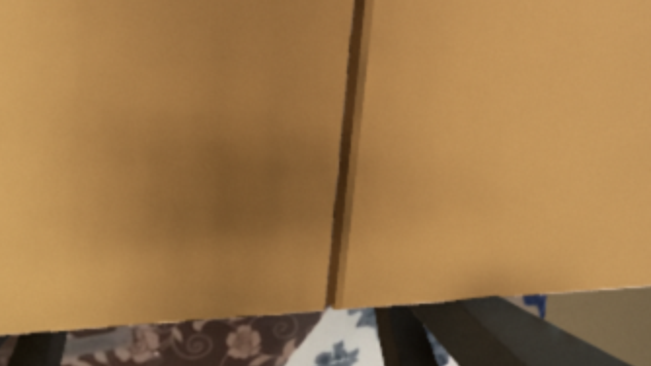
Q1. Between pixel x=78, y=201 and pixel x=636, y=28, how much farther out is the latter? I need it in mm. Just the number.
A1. 30

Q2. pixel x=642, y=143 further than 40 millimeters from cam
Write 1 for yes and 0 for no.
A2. 1

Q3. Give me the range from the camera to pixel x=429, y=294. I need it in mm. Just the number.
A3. 83

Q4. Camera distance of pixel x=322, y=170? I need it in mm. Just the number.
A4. 70

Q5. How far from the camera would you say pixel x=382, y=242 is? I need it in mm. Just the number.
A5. 77

